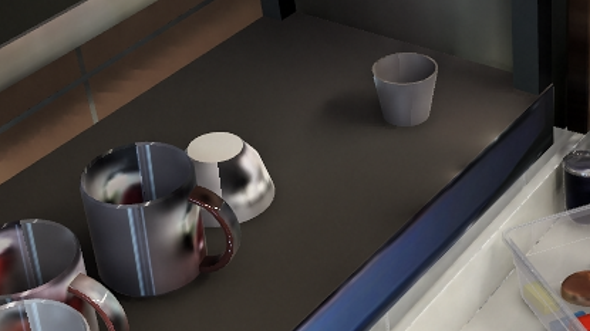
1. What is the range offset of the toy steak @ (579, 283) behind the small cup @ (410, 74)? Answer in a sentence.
The toy steak @ (579, 283) is more remote from the camera than the small cup @ (410, 74) by 76.9 cm.
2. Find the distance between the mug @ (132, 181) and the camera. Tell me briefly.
The mug @ (132, 181) appears at a camera distance of 85.7 cm.
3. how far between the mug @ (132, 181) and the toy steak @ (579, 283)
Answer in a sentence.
Between the mug @ (132, 181) and the toy steak @ (579, 283), the distance is 108.9 cm.
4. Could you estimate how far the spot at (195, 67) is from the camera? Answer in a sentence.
The photo places the spot at (195, 67) at a depth of 110.8 cm.
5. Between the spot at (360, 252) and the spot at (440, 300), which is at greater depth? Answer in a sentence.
Given the spot at (360, 252) and the spot at (440, 300), the farther one from the lens is the spot at (440, 300).
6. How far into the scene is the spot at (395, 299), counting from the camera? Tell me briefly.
The spot at (395, 299) is at a depth of 89.2 cm.
